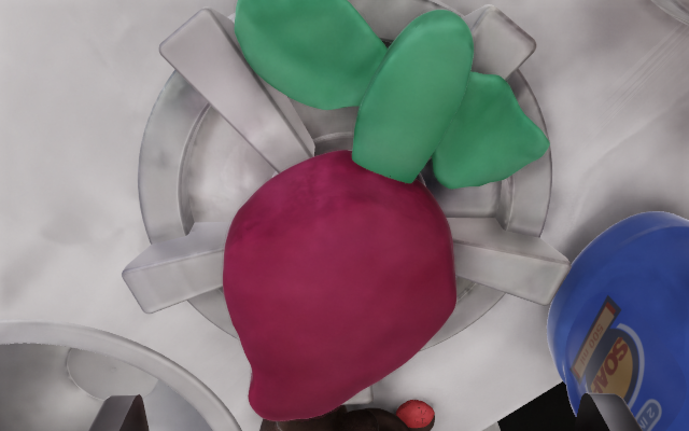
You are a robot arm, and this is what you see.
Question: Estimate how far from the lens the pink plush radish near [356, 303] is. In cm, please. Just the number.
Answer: 13.1

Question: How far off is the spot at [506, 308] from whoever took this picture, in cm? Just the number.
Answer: 20.9

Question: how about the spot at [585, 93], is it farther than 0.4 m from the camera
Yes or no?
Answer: No

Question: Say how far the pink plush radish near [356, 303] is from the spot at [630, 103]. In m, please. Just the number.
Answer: 0.112

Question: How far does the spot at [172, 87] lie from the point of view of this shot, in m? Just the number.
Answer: 0.155

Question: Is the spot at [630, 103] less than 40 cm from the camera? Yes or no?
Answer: Yes

